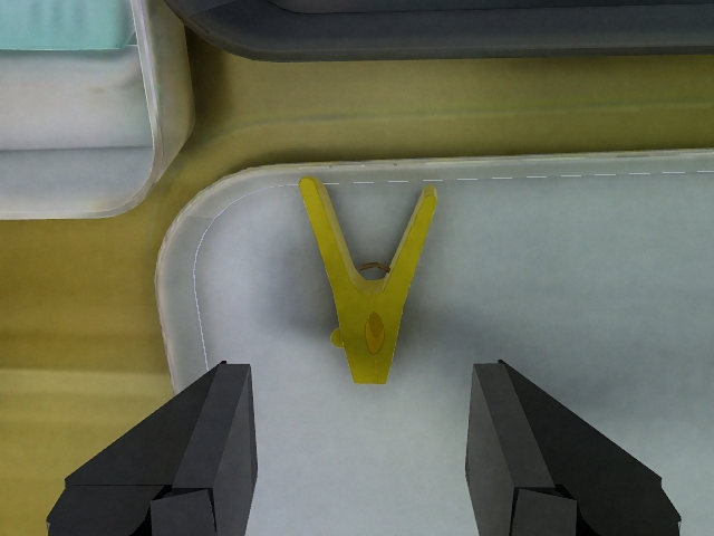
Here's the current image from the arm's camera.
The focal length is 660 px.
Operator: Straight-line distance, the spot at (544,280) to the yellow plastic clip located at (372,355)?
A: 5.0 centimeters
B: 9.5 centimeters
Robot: A
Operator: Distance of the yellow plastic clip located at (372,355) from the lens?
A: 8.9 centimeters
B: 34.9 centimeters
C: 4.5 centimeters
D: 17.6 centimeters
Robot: D
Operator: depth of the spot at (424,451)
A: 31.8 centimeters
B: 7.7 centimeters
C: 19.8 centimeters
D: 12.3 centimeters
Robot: C
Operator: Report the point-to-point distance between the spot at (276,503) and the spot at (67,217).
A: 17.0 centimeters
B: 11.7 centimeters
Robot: B
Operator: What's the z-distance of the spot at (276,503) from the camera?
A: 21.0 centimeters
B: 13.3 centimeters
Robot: A
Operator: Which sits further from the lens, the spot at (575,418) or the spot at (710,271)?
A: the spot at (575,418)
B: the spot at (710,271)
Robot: B
